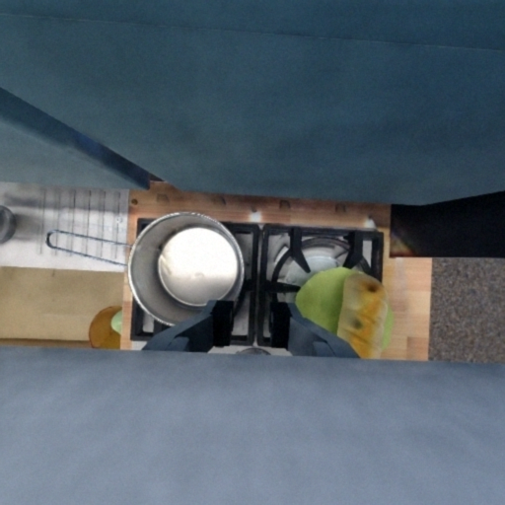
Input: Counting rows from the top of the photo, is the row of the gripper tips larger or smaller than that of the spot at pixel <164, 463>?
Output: Smaller.
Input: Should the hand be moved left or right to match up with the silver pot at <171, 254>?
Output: Left.
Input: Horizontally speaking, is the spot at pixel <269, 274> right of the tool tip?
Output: Yep.
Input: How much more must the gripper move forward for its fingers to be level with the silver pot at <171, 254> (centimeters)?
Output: 6.2 cm.
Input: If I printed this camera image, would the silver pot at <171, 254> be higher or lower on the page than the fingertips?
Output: Higher.
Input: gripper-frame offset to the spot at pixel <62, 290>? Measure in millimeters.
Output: Left: 356 mm, down: 65 mm and forward: 170 mm.
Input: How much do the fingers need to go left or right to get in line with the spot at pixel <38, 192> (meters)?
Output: Left: 0.264 m.
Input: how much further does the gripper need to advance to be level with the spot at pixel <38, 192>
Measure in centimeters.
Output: 10.3 cm.
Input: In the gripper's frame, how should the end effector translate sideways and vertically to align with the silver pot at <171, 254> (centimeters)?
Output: Left: 8.4 cm and up: 2.4 cm.
